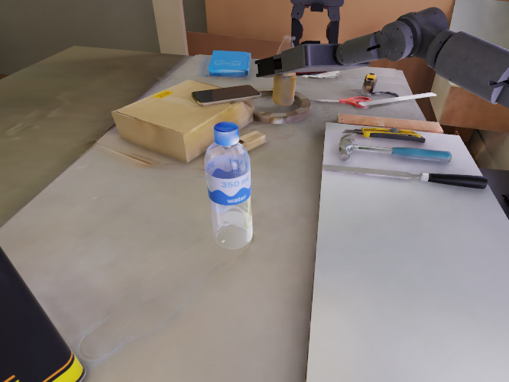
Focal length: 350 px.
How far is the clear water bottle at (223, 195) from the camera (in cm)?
50.0
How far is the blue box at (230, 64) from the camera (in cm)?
123.4
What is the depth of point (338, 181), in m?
0.708
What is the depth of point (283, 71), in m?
0.806
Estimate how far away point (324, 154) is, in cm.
78.9
